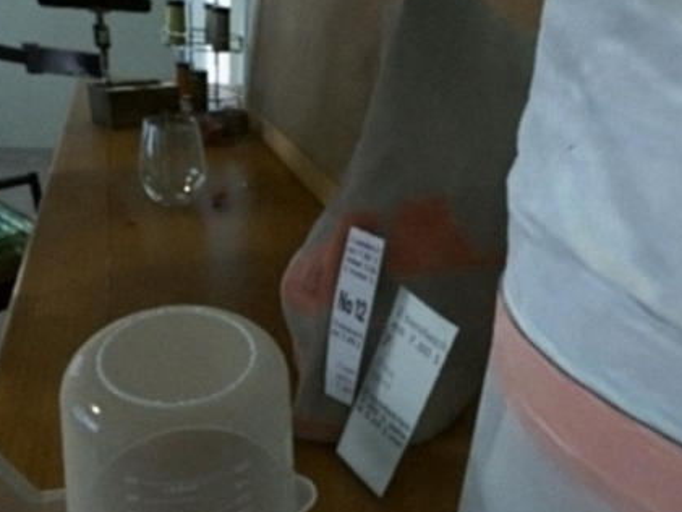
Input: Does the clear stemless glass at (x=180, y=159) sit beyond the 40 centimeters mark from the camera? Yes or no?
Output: yes
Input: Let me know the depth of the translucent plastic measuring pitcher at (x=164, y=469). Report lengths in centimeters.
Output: 19.0 centimeters
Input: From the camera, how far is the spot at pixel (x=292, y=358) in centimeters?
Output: 42.2 centimeters
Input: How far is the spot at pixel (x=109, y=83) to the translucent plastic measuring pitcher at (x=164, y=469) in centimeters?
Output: 86.7 centimeters
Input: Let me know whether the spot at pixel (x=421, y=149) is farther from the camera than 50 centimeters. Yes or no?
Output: no
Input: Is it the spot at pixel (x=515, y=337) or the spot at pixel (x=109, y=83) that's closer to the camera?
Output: the spot at pixel (x=515, y=337)
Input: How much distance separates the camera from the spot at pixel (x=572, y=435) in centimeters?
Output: 14.6 centimeters
